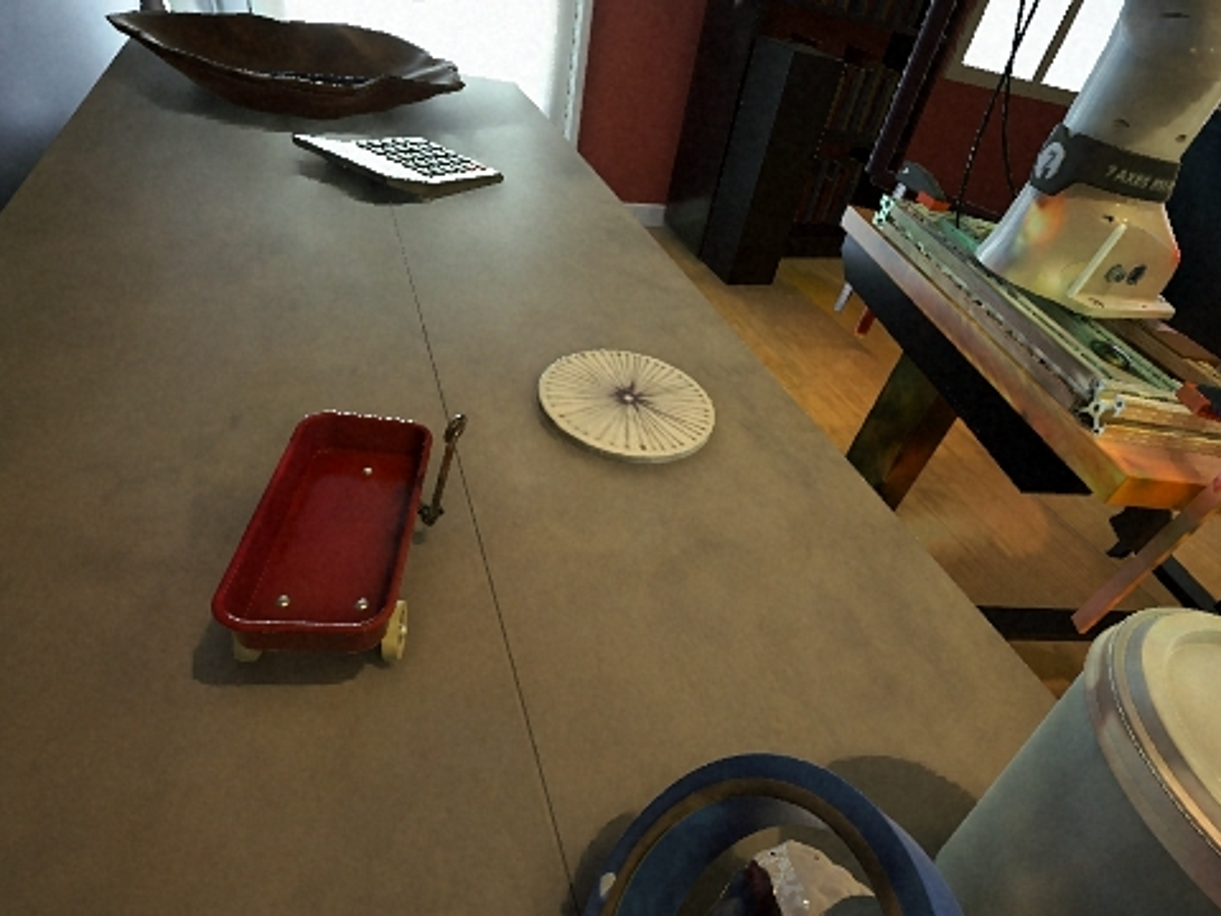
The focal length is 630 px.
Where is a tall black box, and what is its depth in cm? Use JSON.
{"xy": [810, 80], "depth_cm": 203.2}
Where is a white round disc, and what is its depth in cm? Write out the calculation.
Position in the image: (576, 400)
Opposite edges: (539, 385), (711, 428)
Apparent size = sqrt((711 - 539)^2 + (428 - 385)^2) = 177 px
Real size: about 10.1 cm
Depth = focal length * real size / apparent size = 630 * 10.1 / 177 = 35.9 cm
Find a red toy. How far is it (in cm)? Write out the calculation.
Position in the image: (309, 566)
Opposite edges: (254, 509), (406, 554)
Apparent size = sqrt((406 - 254)^2 + (554 - 509)^2) = 159 px
Real size: about 5.2 cm
Depth = focal length * real size / apparent size = 630 * 5.2 / 159 = 20.6 cm
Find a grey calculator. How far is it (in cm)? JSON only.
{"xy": [382, 159], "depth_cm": 54.1}
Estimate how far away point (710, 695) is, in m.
0.242
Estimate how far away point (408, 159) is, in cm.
55.0
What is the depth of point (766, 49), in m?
2.046
